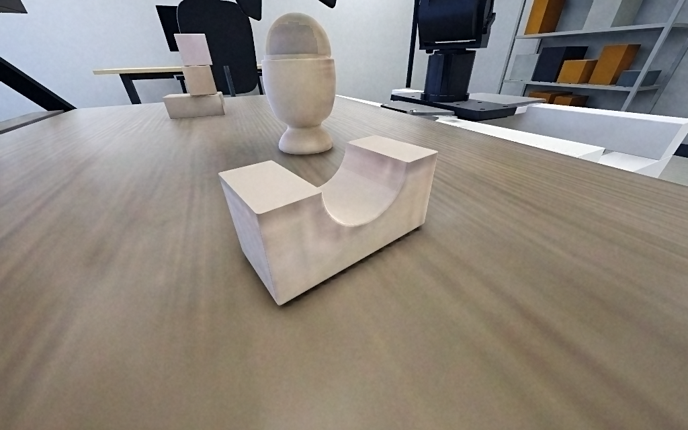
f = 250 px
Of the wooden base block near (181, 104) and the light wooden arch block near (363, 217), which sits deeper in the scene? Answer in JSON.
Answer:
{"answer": "wooden base block"}
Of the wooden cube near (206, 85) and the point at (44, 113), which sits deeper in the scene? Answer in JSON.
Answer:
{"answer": "point at (44, 113)"}
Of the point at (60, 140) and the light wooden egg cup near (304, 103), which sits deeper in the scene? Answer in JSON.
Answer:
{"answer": "point at (60, 140)"}
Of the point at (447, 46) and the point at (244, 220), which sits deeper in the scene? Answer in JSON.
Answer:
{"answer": "point at (447, 46)"}
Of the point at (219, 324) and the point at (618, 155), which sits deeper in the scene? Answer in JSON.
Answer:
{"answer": "point at (618, 155)"}
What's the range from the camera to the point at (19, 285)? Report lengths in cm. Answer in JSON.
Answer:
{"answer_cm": 7.7}
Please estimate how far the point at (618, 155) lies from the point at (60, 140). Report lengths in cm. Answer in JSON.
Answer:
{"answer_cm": 58.9}
